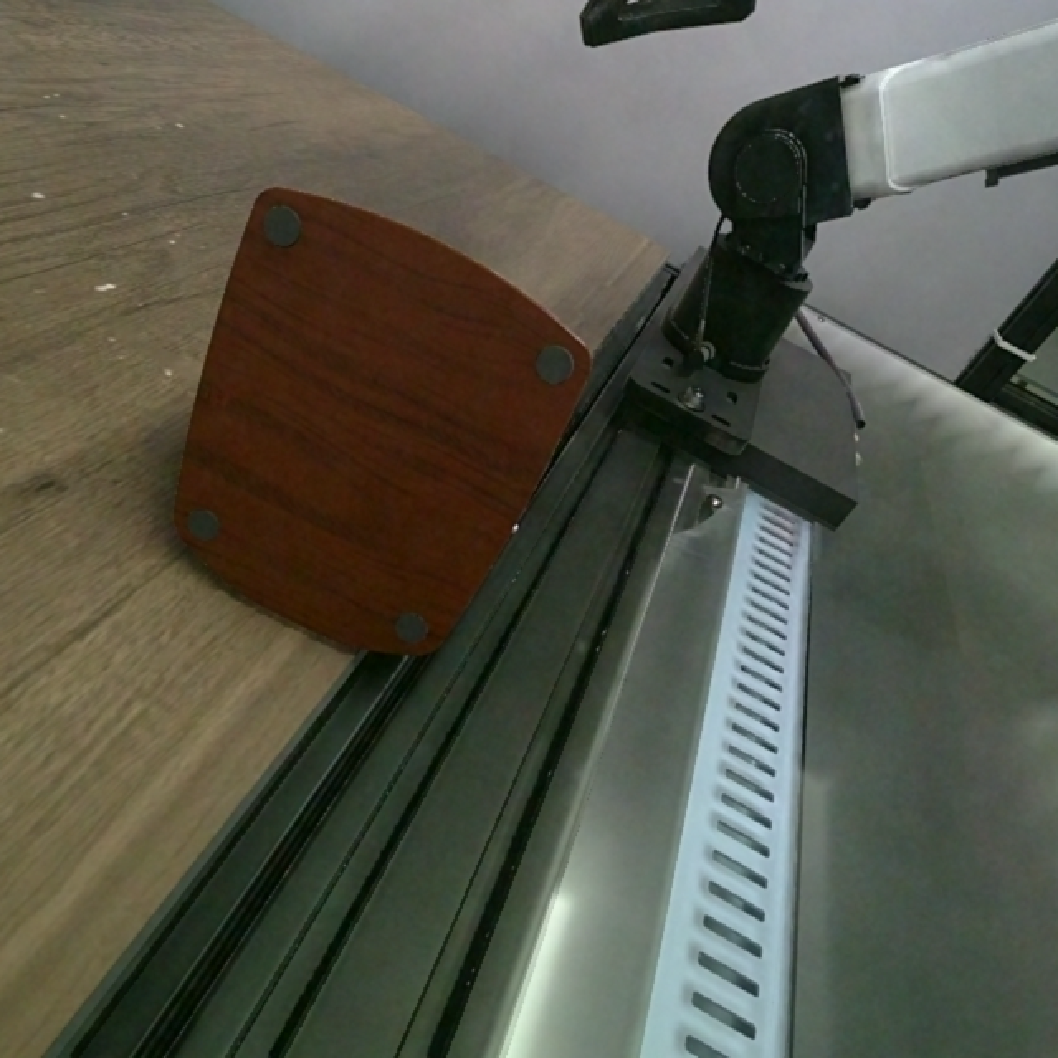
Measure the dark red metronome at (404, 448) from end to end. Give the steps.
Real span ≈ 9.3 cm
Edge pixels: (205, 356), (525, 505)
Span in pixels = √((525 - 205)² + (505 - 356)²) = 353 px
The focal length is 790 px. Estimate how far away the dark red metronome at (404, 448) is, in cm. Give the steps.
Distance from the camera = focal length × real span / span in pixels = 790 × 9.3 / 353 = 20.8 cm
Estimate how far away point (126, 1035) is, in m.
0.16
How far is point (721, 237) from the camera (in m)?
0.45
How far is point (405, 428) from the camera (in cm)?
20.7
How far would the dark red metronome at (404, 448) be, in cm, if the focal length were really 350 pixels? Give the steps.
Distance from the camera = focal length × real span / span in pixels = 350 × 9.3 / 353 = 9.2 cm
